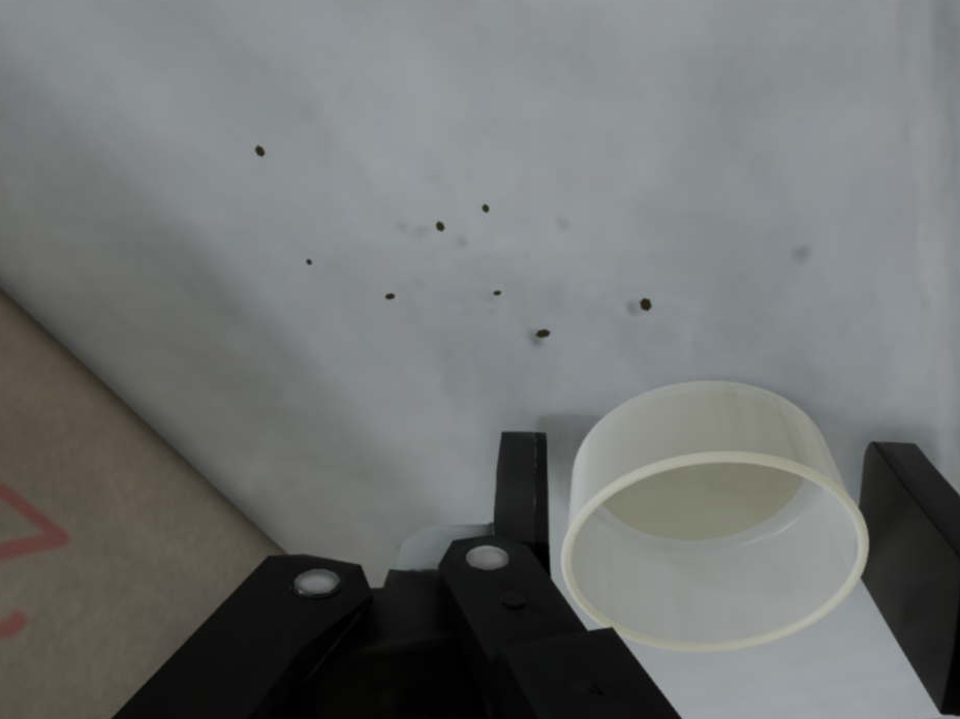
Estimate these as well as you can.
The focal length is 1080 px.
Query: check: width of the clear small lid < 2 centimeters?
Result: No.
